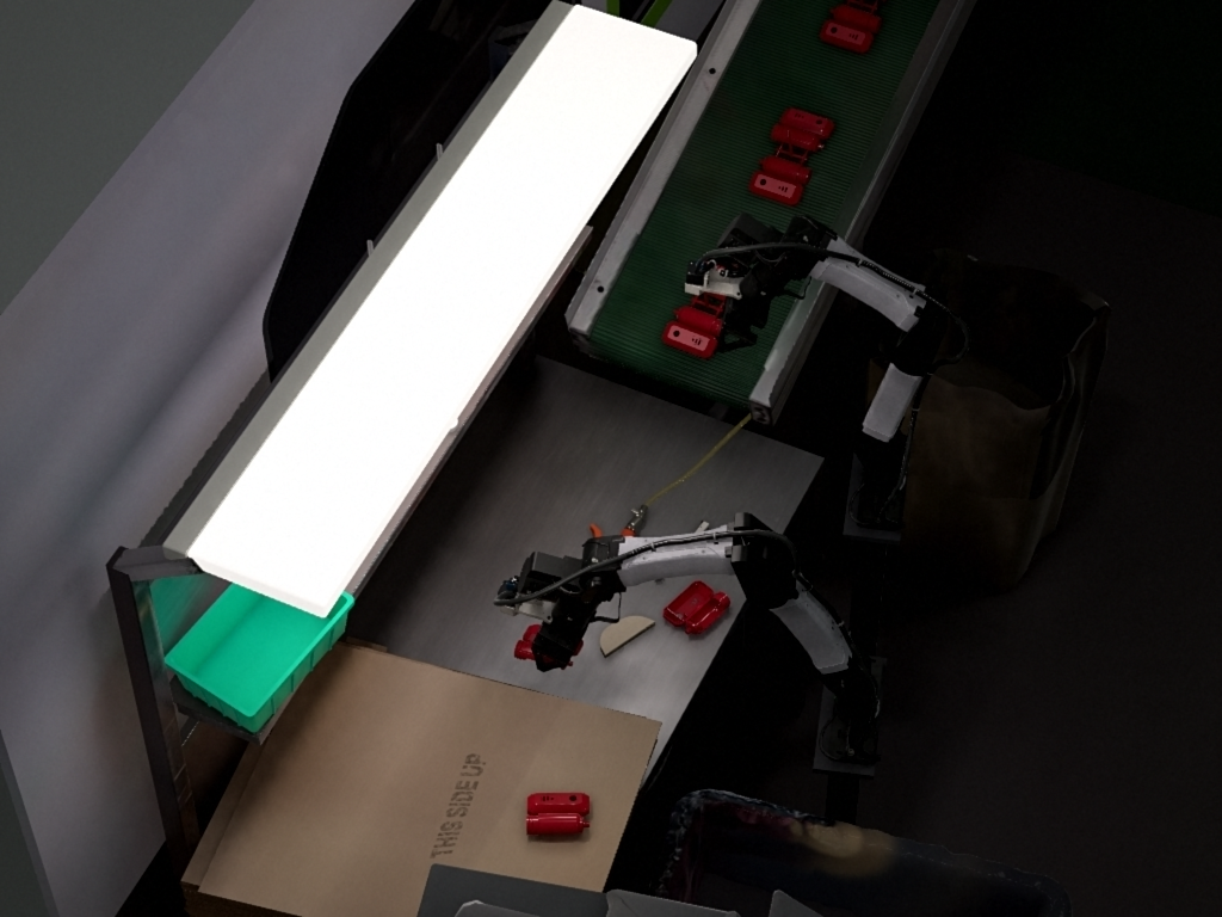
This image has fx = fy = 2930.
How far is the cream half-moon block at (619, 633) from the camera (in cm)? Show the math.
Physical span ≈ 9.0 cm
Edges: (600, 646), (644, 617)
Span in pixels = sqrt((644 - 600)^2 + (646 - 617)^2) = 53 px
Depth = focal length * physical span / span in pixels = 2930 * 9.0 / 53 = 497.5 cm
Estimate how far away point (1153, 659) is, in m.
5.585
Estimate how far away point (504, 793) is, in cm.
433.6
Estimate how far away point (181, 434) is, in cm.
404.4
